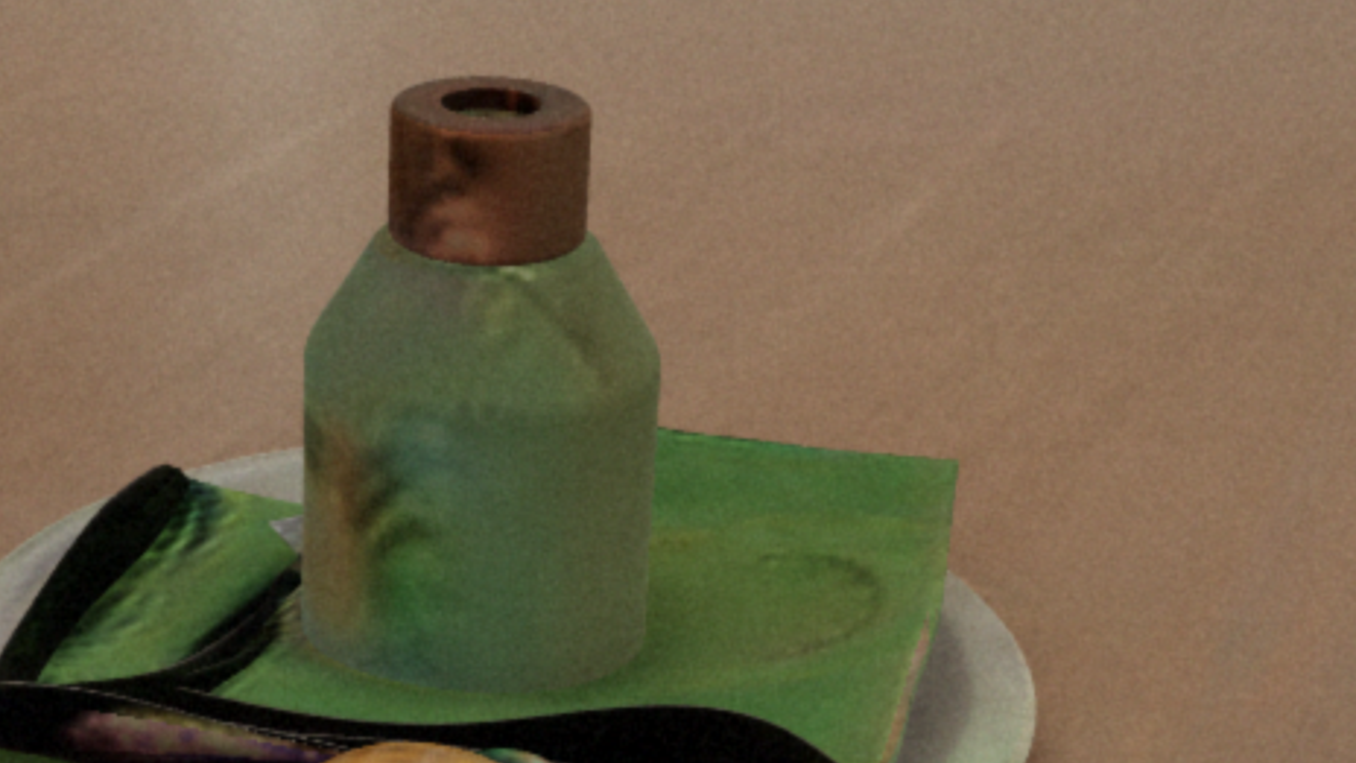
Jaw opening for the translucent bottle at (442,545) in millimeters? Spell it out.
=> sixty-three millimetres
